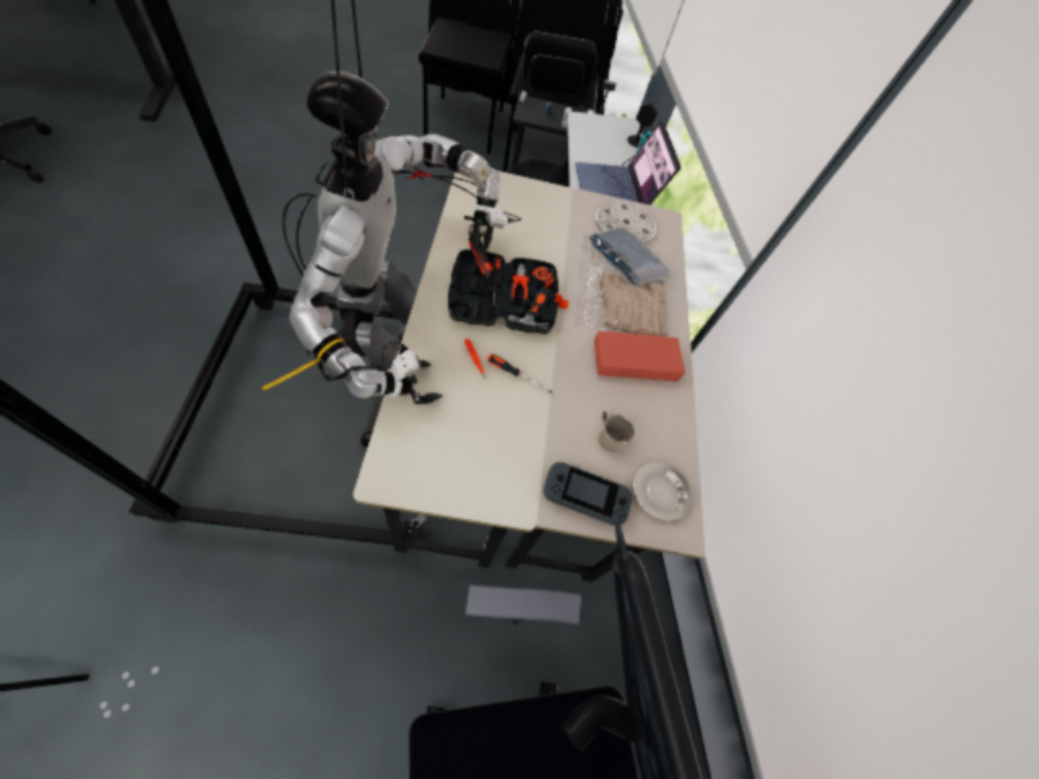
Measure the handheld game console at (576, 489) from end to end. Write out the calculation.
Actual size ≈ 19.3 cm
Edge pixels: (545, 477), (629, 510)
Apparent size = √((629 − 545)² + (510 − 477)²) = 90 px
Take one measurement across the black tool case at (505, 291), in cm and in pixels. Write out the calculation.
Actual size ≈ 32.5 cm
Edge pixels: (451, 283), (567, 301)
Apparent size = √((567 − 451)² + (301 − 283)²) = 117 px
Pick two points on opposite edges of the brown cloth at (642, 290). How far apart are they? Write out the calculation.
Actual size ≈ 29.7 cm
Edge pixels: (578, 281), (678, 296)
Apparent size = √((678 − 578)² + (296 − 281)²) = 101 px
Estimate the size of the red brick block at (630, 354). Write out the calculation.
Actual size ≈ 22.8 cm
Edge pixels: (595, 352), (681, 359)
Apparent size = √((681 − 595)² + (359 − 352)²) = 86 px
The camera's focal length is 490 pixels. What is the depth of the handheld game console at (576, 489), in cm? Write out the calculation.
Depth = focal length × actual size ÷ apparent size = 490 × 19.3 ÷ 90 = 105.1 cm
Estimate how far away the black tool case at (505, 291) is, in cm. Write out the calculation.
Depth = focal length × actual size ÷ apparent size = 490 × 32.5 ÷ 117 = 136.1 cm
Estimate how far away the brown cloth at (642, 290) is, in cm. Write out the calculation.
Depth = focal length × actual size ÷ apparent size = 490 × 29.7 ÷ 101 = 144.1 cm
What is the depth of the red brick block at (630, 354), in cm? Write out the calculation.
Depth = focal length × actual size ÷ apparent size = 490 × 22.8 ÷ 86 = 129.9 cm
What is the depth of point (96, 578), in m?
1.531
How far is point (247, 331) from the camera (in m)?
2.059
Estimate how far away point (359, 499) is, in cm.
101.2
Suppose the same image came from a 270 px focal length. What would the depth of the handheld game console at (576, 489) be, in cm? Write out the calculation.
Depth = focal length × actual size ÷ apparent size = 270 × 19.3 ÷ 90 = 57.9 cm
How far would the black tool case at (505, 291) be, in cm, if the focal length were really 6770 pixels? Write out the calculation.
Depth = focal length × actual size ÷ apparent size = 6770 × 32.5 ÷ 117 = 1880.6 cm
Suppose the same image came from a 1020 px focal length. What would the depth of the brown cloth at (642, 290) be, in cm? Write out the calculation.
Depth = focal length × actual size ÷ apparent size = 1020 × 29.7 ÷ 101 = 299.9 cm
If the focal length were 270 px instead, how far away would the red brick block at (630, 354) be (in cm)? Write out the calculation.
Depth = focal length × actual size ÷ apparent size = 270 × 22.8 ÷ 86 = 71.6 cm
